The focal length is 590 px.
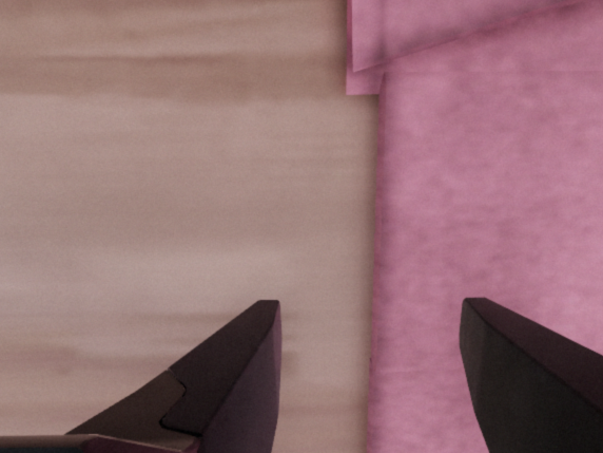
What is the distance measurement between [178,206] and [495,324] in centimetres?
7.9

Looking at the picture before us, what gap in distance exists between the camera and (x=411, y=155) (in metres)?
0.13

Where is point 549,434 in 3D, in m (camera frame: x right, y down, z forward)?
(0.033, 0.027, 0.074)

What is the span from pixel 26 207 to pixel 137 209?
0.083 feet

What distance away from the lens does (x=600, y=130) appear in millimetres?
131

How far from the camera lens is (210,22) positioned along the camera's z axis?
127mm

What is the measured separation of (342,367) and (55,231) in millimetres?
80

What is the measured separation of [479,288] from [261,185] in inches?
2.32

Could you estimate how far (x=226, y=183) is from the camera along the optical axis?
0.453 ft

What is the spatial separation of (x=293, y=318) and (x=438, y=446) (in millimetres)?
56

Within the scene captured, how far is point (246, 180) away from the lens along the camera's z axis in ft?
0.45

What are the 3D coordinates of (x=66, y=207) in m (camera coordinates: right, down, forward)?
(-0.054, -0.004, 0.139)

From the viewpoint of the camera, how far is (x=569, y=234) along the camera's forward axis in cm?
14.0

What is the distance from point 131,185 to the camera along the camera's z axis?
13.8cm

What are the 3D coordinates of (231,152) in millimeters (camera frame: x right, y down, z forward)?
(-16, -16, 136)

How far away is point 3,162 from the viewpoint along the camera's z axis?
0.14m

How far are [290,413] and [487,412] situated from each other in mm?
77

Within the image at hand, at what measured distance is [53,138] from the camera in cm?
13.4
